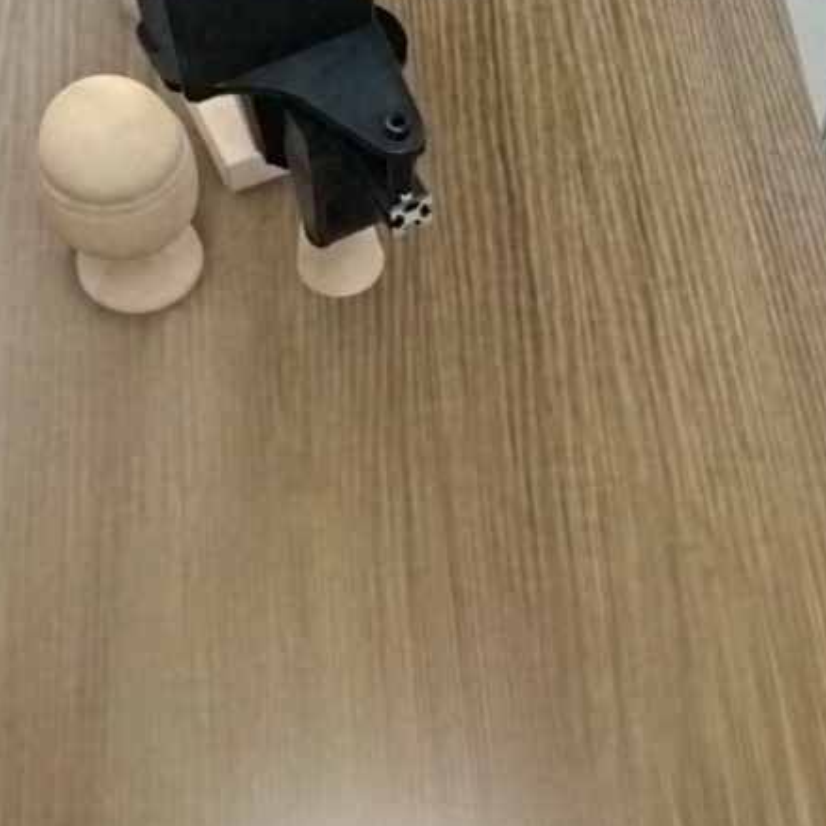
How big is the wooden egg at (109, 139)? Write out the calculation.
Actual size ≈ 4.1 cm
Edges: (39, 139), (178, 139)
Size in pixels = 178 - 39 = 139 px
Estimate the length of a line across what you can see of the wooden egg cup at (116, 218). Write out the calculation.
Actual size ≈ 4.4 cm
Edges: (58, 231), (197, 201)
Size in pixels = √((197 - 58)² + (231 - 201)²) = 142 px
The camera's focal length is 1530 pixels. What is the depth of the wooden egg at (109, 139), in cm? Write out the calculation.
Depth = focal length × actual size / size in pixels = 1530 × 4.1 / 139 = 45.1 cm
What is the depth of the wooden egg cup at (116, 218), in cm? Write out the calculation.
Depth = focal length × actual size / size in pixels = 1530 × 4.4 / 142 = 47.4 cm
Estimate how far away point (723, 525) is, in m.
0.46
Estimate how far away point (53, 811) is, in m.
0.42
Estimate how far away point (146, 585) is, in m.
0.46
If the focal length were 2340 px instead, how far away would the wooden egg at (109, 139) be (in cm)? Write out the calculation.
Depth = focal length × actual size / size in pixels = 2340 × 4.1 / 139 = 69.0 cm
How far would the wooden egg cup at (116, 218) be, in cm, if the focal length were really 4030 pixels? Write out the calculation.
Depth = focal length × actual size / size in pixels = 4030 × 4.4 / 142 = 124.9 cm
